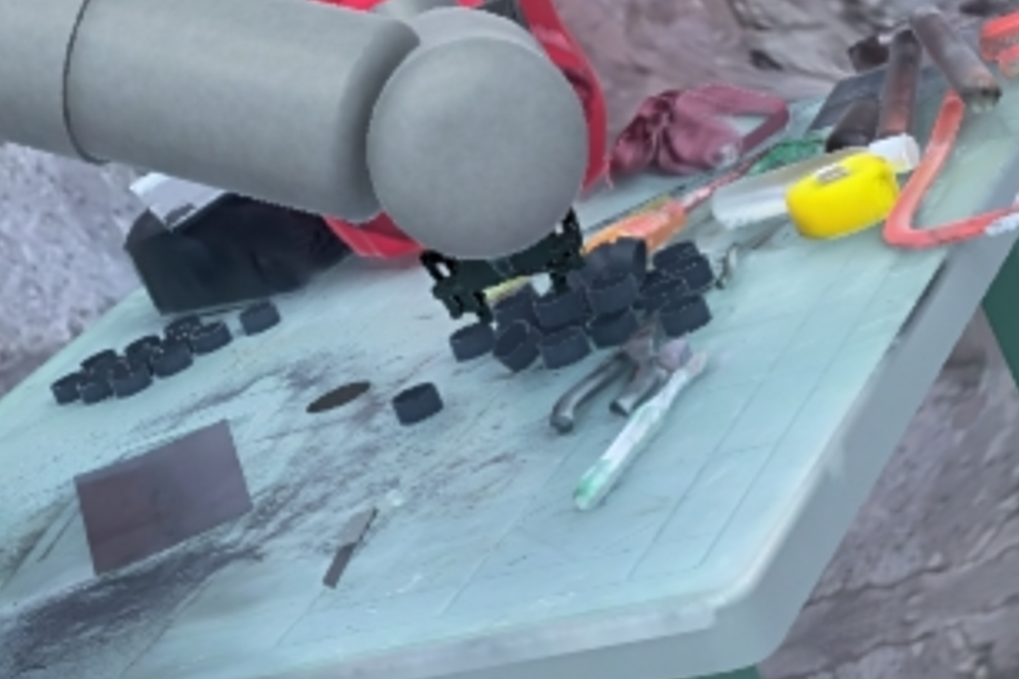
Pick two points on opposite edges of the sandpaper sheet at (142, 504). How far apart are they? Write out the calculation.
Actual span: about 10.8 cm
Edges: (83, 527), (242, 467)
Apparent span = sqrt((242 - 83)^2 + (527 - 467)^2) = 170 px
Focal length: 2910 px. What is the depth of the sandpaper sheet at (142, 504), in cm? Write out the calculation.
Distance = focal length * actual span / apparent span = 2910 * 10.8 / 170 = 184.9 cm
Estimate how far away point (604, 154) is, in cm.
211.6
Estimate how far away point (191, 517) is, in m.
1.76
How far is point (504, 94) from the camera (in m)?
1.12
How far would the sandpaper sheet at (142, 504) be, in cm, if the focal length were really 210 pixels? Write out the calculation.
Distance = focal length * actual span / apparent span = 210 * 10.8 / 170 = 13.3 cm
